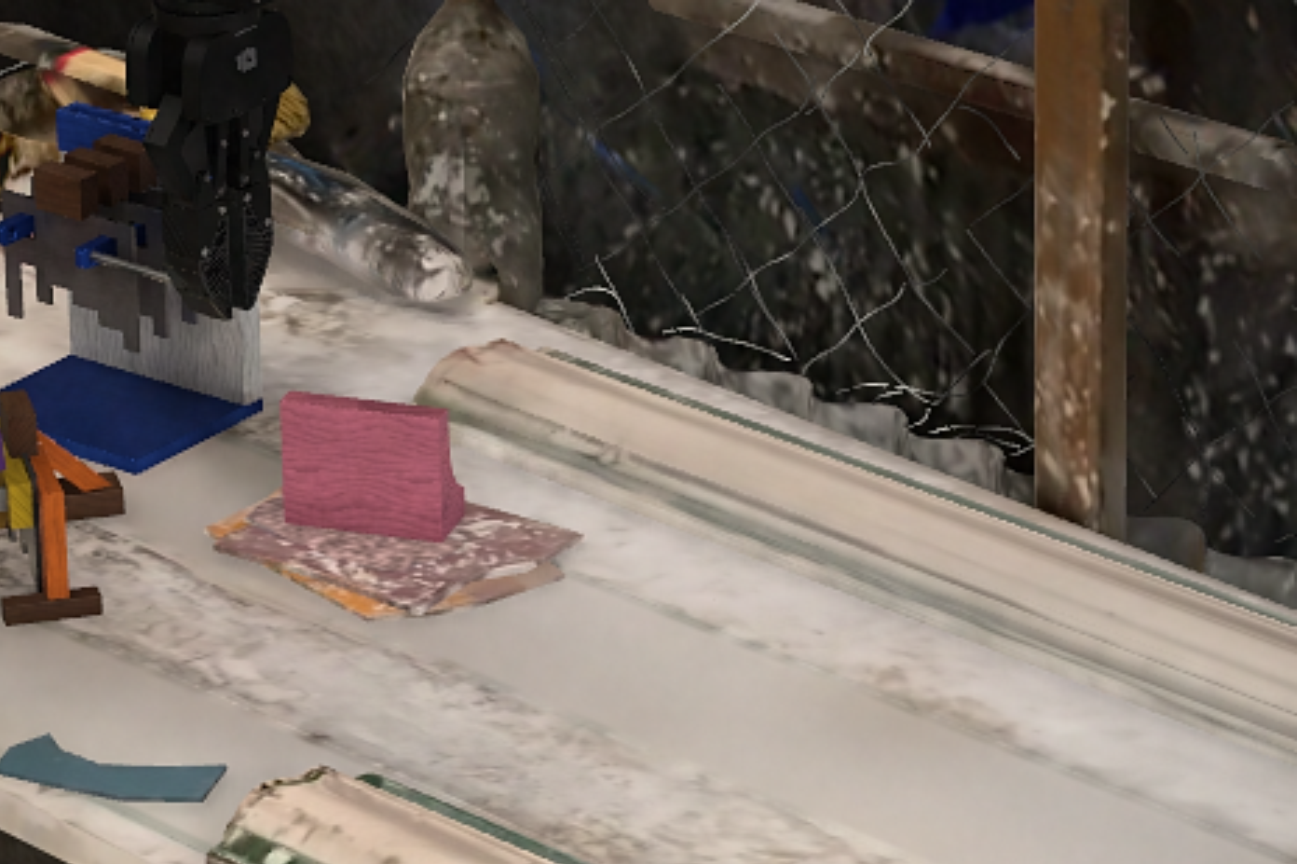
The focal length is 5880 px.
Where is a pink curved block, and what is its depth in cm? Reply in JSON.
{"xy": [325, 465], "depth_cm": 314.3}
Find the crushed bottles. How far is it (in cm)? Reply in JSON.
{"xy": [378, 253], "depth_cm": 343.7}
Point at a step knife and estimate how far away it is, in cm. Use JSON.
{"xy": [62, 202], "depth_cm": 323.1}
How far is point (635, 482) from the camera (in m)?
3.199
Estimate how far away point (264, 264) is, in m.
3.163
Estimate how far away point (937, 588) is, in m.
3.061
